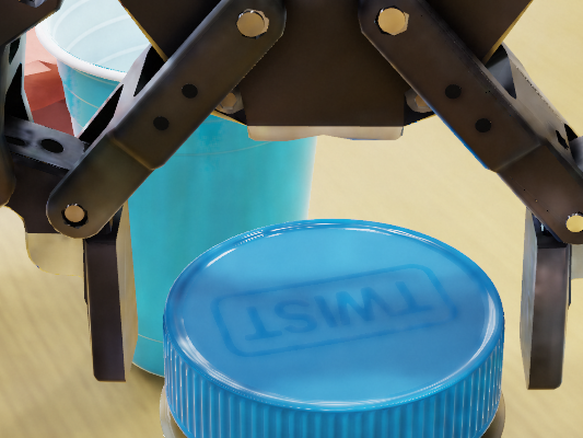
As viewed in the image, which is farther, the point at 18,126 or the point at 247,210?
the point at 247,210

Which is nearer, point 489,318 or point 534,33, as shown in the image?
point 489,318

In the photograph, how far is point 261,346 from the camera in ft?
1.019

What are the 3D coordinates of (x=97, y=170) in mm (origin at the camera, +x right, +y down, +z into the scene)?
(-38, -9, 299)

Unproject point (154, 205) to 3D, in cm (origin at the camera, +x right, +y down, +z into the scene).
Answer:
(-4.1, -0.4, 46.2)

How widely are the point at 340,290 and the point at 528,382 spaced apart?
44 mm

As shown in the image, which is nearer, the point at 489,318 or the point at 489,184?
the point at 489,318

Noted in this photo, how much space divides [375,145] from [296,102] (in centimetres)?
35.3

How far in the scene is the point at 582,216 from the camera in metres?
0.299

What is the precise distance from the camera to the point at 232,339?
0.312m

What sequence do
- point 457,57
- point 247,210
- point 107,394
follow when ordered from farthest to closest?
point 107,394 > point 247,210 > point 457,57

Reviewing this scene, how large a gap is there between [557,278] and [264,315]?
0.061 metres

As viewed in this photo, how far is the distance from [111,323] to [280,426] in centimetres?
4.8

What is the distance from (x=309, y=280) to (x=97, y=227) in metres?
0.051

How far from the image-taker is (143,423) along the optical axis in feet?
1.596

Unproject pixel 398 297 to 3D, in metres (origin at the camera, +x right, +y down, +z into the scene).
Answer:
(0.023, 0.017, 0.326)

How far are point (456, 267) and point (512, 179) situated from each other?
39 millimetres

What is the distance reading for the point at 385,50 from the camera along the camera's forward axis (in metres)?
0.280

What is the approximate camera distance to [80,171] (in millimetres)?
300

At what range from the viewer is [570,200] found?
0.979ft

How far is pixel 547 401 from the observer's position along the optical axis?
0.494 meters

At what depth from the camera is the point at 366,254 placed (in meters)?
0.340

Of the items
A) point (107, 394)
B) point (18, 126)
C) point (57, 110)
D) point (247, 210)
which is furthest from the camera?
point (57, 110)
